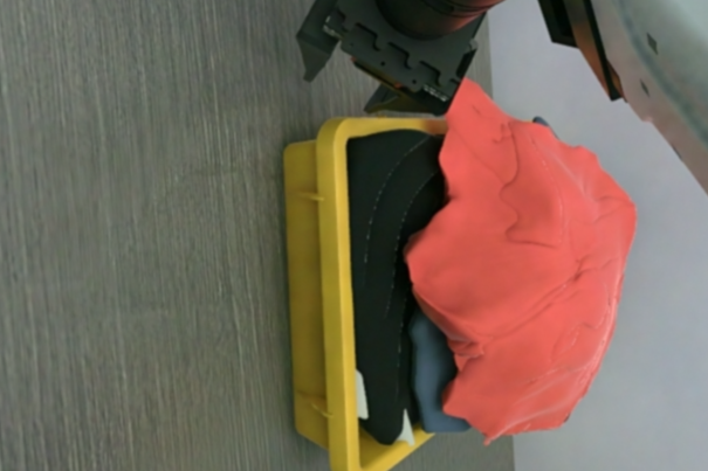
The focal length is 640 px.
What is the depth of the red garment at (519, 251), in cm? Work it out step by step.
Actual span: about 23.1 cm
Edges: (468, 423), (555, 136)
Apparent span = sqrt((555 - 468)^2 + (423 - 136)^2) = 300 px
Depth = focal length * actual span / apparent span = 640 * 23.1 / 300 = 49.3 cm
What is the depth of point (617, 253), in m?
0.562
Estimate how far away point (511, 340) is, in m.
0.433
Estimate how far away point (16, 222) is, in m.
0.313
